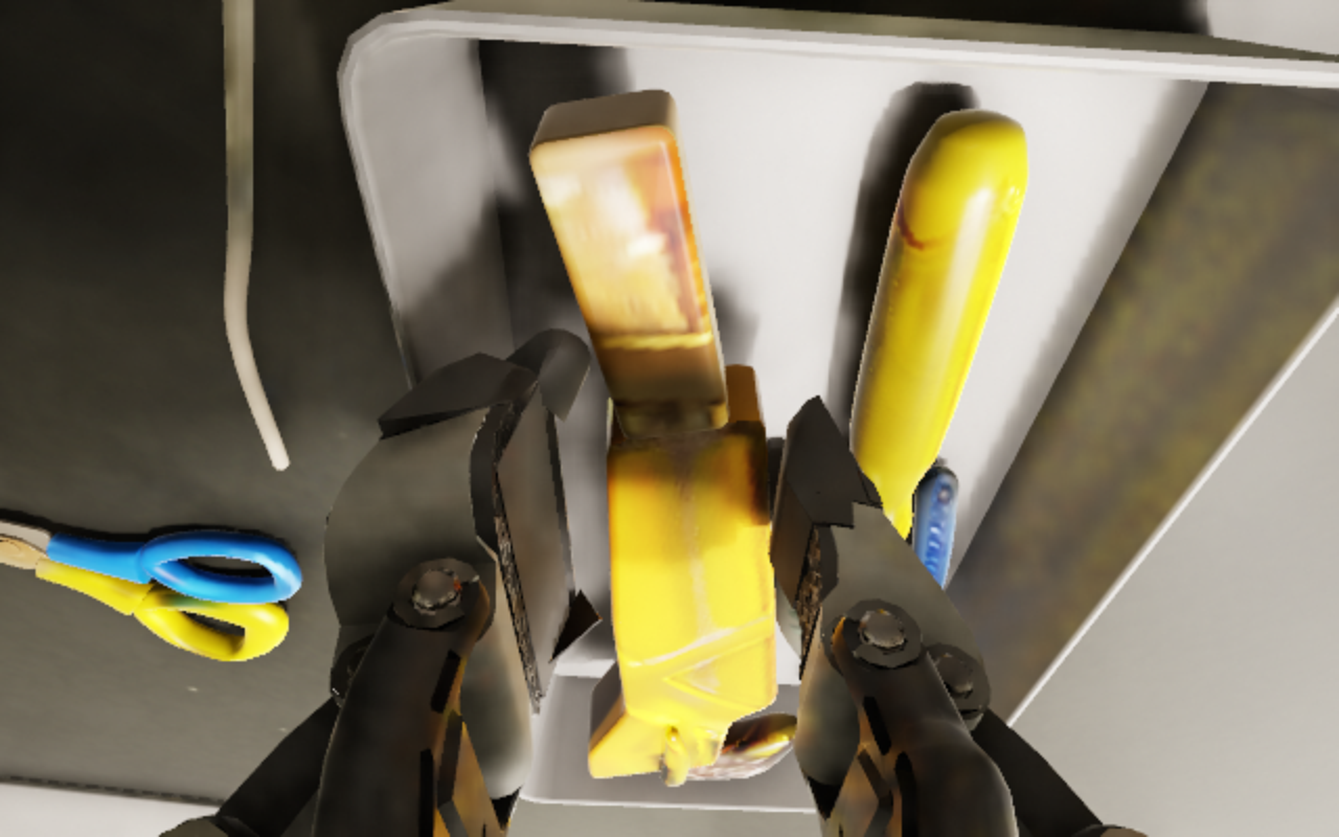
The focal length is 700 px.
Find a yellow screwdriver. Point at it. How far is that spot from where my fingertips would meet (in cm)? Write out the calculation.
Where the fingertips would meet: pixel (682, 431), depth ≈ 13.1 cm
Yellow screwdriver: pixel (927, 321), depth ≈ 11.7 cm
Ahead = object depth - fingertip depth = 11.7 - 13.1 = -1.4 cm
Right of the fingertips ≈ 4.1 cm
Down from the fingertips ≈ -1.9 cm
Distance = √(ahead² + right² + down²) = √((-1.4)² + 4.1² + (-1.9)²) = 4.7 cm
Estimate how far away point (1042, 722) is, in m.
0.257
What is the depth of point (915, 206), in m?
0.109
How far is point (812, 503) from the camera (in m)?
0.105
